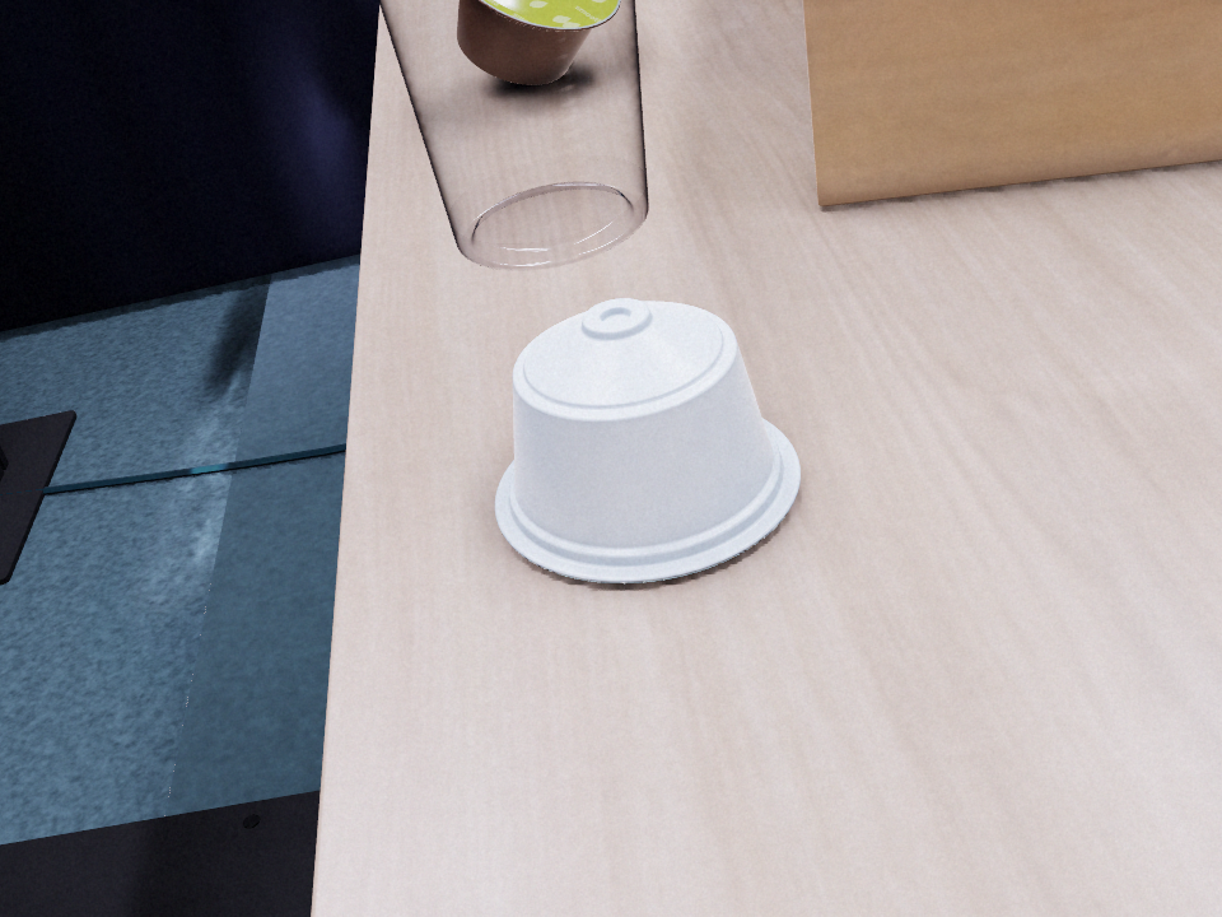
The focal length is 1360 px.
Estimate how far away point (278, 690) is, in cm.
124.2
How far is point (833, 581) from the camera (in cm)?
21.4
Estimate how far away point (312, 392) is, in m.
1.687
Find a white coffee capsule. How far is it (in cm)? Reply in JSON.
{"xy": [642, 440], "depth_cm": 21.5}
